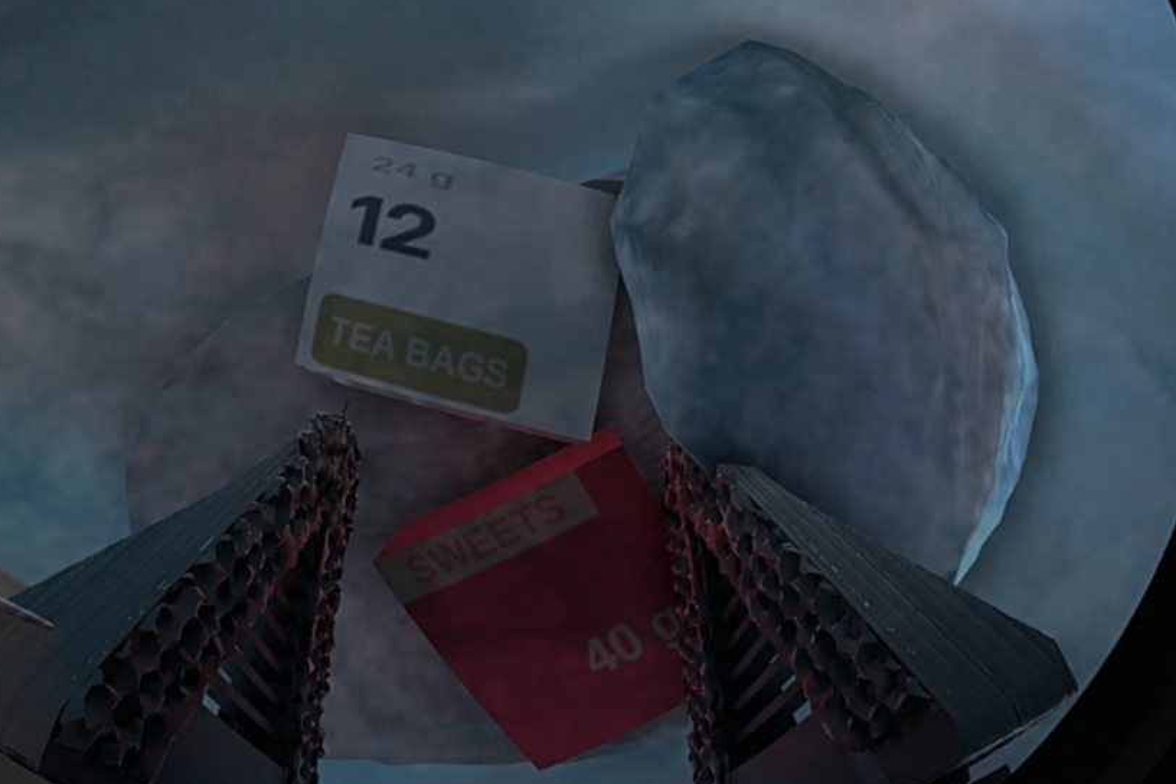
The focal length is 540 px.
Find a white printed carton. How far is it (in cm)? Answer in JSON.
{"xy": [505, 333], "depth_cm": 9.2}
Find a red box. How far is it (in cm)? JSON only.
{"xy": [562, 532], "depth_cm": 9.7}
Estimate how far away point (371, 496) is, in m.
0.124
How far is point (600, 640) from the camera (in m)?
0.097
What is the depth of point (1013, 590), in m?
0.077
